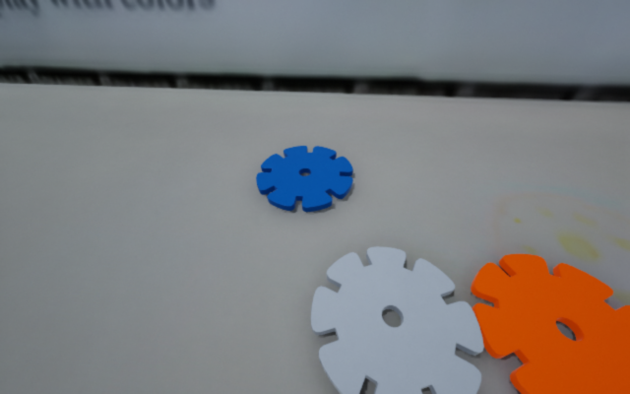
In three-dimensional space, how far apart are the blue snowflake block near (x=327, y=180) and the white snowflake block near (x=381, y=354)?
About 5 centimetres, straight-line.
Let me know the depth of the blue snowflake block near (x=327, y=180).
Approximately 8 centimetres.
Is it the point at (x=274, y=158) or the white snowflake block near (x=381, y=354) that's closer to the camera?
The white snowflake block near (x=381, y=354) is nearer the lens.
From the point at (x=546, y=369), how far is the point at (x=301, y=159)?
Just about 8 centimetres.
